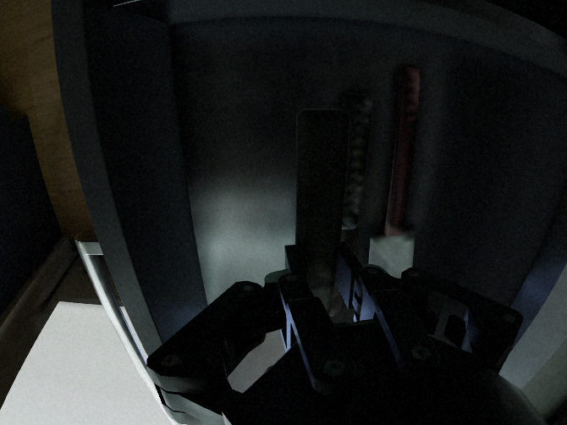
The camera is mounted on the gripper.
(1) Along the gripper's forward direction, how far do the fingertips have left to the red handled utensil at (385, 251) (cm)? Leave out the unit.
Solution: 11.2
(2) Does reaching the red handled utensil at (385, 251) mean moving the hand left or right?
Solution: right
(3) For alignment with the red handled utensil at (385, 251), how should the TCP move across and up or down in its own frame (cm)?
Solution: 10.0 to the right / 4.7 down
